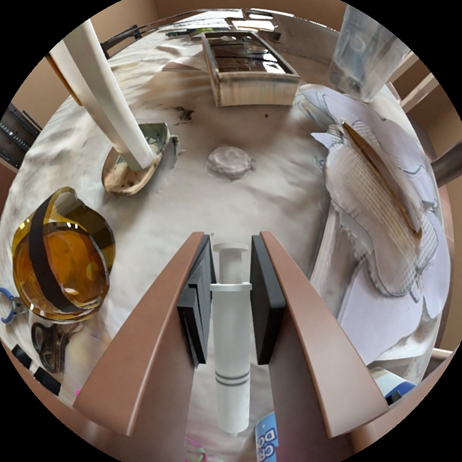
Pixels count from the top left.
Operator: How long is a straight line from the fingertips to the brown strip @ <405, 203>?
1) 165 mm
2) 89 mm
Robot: 1
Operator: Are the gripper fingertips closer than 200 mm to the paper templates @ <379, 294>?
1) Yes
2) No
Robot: 1
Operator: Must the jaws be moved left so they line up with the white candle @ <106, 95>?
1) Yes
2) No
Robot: 1
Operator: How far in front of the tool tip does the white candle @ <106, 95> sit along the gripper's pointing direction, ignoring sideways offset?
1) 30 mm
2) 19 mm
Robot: 2
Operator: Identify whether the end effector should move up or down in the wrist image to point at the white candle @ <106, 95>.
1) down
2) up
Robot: 2
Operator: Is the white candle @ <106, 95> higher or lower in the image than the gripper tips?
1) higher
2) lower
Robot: 1
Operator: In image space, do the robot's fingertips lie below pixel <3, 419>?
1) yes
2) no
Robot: 2
